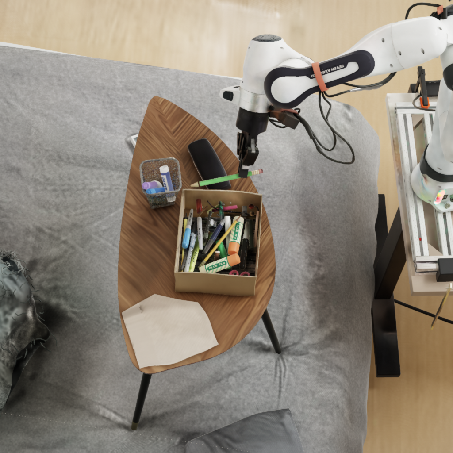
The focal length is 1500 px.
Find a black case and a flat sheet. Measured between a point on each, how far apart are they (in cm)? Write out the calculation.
Black case: pixel (203, 157), depth ≈ 383.6 cm
Flat sheet: pixel (176, 337), depth ≈ 365.4 cm
Offset in the image plane ≈ 45.4 cm
Depth offset = 383.6 − 365.4 = 18.2 cm
Total distance = √(offset in the image plane² + depth offset²) = √(45.4² + 18.2²) = 48.9 cm
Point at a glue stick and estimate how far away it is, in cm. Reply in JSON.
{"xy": [238, 231], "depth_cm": 369.9}
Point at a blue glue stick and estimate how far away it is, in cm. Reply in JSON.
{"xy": [166, 178], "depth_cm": 376.0}
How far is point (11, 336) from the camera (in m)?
4.06
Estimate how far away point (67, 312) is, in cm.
414.7
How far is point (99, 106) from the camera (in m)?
4.47
